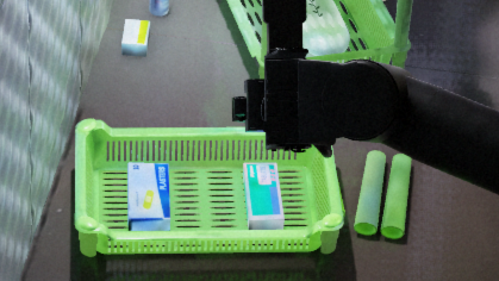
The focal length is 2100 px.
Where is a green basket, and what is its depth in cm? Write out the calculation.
Location: (325, 198)
Endpoints: (75, 188), (337, 188)
Size in pixels = 337 − 75 = 262 px
Physical size ≈ 30.1 cm
Depth = focal length × physical size / size in pixels = 2100 × 30.1 / 262 = 241.3 cm
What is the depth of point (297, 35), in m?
2.164
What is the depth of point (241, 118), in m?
2.263
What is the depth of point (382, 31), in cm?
268.3
